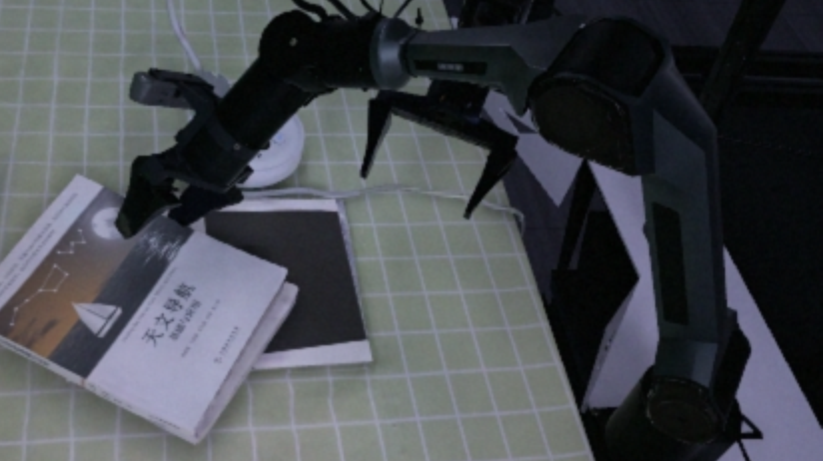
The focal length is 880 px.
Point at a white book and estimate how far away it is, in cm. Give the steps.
Position in the image: (104, 326)
Edge pixels: (18, 241), (241, 357)
Size in pixels = √((241 - 18)² + (357 - 241)²) = 251 px
True size ≈ 24.3 cm
Depth = focal length × true size / size in pixels = 880 × 24.3 / 251 = 85.2 cm
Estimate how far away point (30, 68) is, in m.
1.07
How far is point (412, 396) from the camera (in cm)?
83.8
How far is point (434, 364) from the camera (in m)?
0.86
